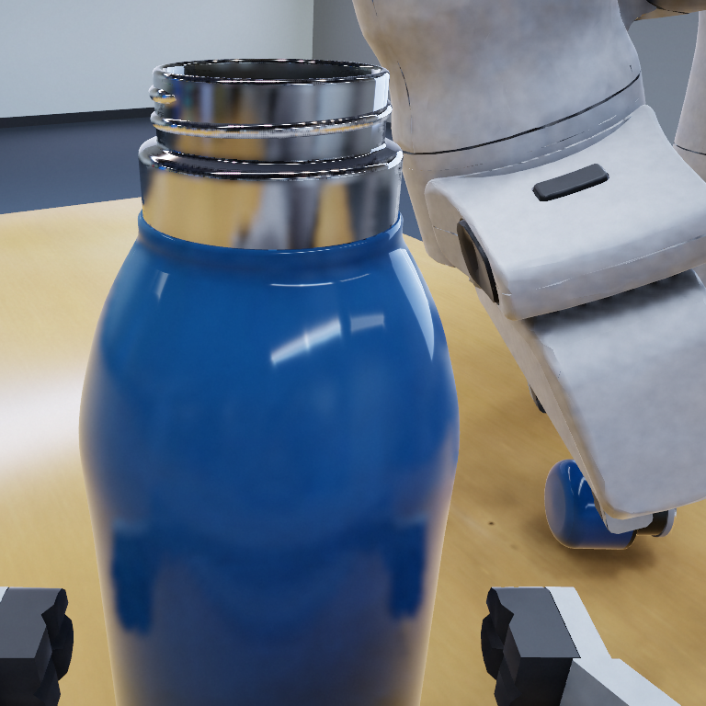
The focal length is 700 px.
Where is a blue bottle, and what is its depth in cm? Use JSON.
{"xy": [305, 488], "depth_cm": 9.6}
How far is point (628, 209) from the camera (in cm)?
20.1
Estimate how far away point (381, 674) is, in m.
0.120
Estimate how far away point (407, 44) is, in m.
0.230
